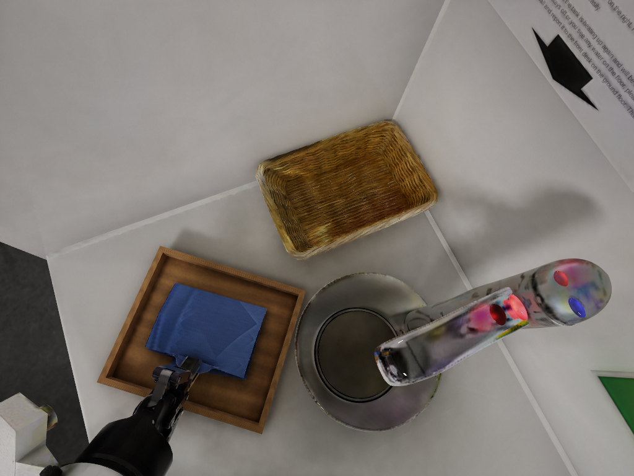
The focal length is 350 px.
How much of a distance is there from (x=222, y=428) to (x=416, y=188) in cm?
44.9

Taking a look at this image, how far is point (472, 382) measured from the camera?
1.683 ft

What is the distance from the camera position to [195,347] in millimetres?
468

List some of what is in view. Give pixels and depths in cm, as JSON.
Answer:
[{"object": "wooden tray wall", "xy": [189, 258], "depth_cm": 50.6}, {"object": "blue folded cloth", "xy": [181, 317], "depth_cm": 47.8}, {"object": "brown wicker basket", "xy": [378, 170], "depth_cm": 60.5}]

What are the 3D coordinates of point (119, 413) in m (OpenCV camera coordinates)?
(-0.261, 0.231, 0.464)

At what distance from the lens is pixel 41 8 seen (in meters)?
0.238

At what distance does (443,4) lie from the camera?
39.1 cm

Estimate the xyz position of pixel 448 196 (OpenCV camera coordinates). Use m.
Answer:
(0.195, -0.061, 0.523)

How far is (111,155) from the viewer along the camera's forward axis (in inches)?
15.39

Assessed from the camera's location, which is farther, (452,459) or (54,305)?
(54,305)

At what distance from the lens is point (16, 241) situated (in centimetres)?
46.0

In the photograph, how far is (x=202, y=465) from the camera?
45.4cm

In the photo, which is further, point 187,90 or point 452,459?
point 452,459

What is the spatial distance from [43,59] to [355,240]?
426 millimetres

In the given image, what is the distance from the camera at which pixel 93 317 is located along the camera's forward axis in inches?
19.65

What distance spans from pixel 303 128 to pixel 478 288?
31.2 cm

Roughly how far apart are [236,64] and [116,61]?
0.106 m

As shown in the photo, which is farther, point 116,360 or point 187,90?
point 116,360
